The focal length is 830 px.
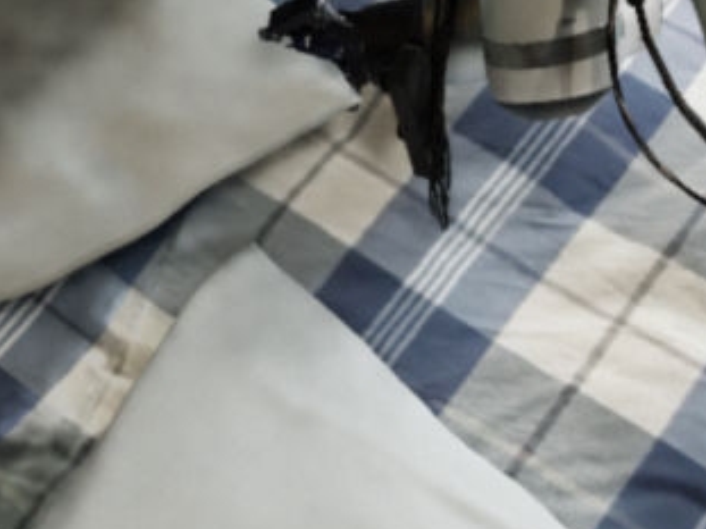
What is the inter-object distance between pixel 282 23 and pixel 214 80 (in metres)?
0.08

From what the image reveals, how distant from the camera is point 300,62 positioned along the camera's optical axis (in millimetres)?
735

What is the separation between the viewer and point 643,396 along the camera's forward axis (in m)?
0.76

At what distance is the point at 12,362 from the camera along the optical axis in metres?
0.75

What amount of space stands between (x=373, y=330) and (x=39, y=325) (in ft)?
1.05

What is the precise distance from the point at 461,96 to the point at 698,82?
0.784 ft

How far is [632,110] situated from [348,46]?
0.998 feet

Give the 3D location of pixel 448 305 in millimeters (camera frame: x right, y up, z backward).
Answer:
(86, -39, -792)

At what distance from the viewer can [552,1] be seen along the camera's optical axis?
1.935 ft

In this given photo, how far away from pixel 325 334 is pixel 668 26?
494mm

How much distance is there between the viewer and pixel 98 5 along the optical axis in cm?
76.3

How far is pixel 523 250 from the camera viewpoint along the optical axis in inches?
32.14

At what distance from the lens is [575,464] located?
737 mm

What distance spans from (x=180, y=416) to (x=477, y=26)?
0.40 m

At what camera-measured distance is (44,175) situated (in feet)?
2.25

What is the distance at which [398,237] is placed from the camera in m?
0.81

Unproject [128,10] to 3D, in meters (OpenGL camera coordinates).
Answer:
(-0.210, 0.235, -0.753)

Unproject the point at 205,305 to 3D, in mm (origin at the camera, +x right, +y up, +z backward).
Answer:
(-133, -36, -723)
